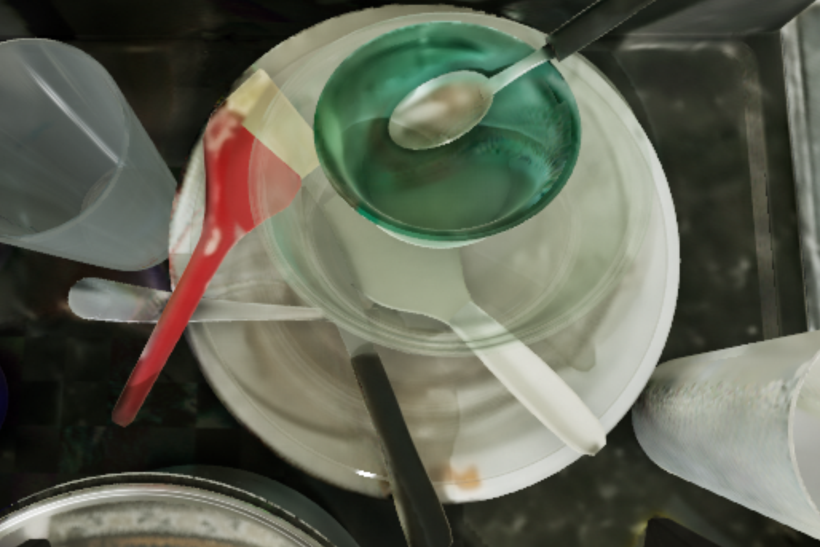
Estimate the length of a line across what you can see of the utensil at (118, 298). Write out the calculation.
Physical span ~ 1.9 cm
Edges: (116, 321), (121, 282)
Apparent span = sqrt((121 - 116)**2 + (321 - 282)**2) = 39 px
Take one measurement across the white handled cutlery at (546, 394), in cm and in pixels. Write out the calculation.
Physical span ~ 2.1 cm
Edges: (530, 411), (562, 379)
Apparent span = sqrt((562 - 530)**2 + (411 - 379)**2) = 45 px
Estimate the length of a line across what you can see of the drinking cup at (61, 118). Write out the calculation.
Physical span ~ 8.3 cm
Edges: (29, 248), (79, 49)
Apparent span = sqrt((79 - 29)**2 + (248 - 49)**2) = 205 px
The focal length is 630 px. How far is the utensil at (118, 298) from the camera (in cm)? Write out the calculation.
Distance from the camera = focal length * physical span / apparent span = 630 * 1.9 / 39 = 30.7 cm
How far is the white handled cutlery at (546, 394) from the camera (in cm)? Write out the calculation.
Distance from the camera = focal length * physical span / apparent span = 630 * 2.1 / 45 = 29.4 cm
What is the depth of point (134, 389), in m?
0.284
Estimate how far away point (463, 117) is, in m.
0.318
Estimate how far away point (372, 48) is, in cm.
30.6
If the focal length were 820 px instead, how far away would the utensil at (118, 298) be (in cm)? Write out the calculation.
Distance from the camera = focal length * physical span / apparent span = 820 * 1.9 / 39 = 39.9 cm
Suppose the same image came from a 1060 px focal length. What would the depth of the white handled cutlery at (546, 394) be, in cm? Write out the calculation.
Distance from the camera = focal length * physical span / apparent span = 1060 * 2.1 / 45 = 49.5 cm
